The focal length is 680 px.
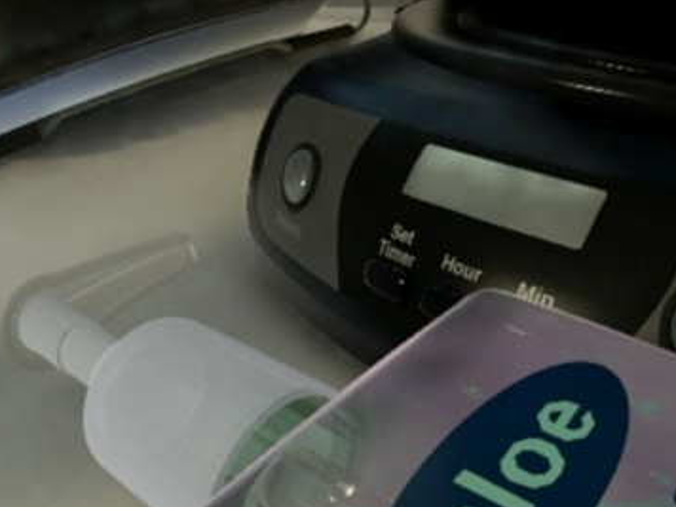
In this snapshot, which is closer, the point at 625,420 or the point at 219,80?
the point at 625,420

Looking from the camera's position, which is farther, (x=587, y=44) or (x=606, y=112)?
(x=587, y=44)

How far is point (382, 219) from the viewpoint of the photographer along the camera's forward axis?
0.121 m

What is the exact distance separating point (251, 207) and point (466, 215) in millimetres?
64

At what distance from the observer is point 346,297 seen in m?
0.125

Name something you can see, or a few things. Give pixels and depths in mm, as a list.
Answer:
- steel dish rack [2,27]: 227 mm

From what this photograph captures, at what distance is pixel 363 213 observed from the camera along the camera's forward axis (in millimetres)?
124

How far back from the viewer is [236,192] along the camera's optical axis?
214mm

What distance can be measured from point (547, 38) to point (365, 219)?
2.77 inches

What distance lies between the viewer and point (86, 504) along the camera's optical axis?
0.102 meters

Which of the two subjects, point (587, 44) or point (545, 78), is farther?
point (587, 44)

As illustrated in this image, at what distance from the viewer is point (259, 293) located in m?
0.158

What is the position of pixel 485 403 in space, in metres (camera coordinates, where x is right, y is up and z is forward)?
(0.014, -0.014, 0.062)

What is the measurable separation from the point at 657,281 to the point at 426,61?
0.077 metres

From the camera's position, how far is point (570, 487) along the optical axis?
0.169 feet

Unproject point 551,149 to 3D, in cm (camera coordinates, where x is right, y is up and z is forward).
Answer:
(3.6, 1.8, 10.9)

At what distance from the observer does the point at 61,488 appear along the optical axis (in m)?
0.106

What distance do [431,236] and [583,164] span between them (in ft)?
0.092
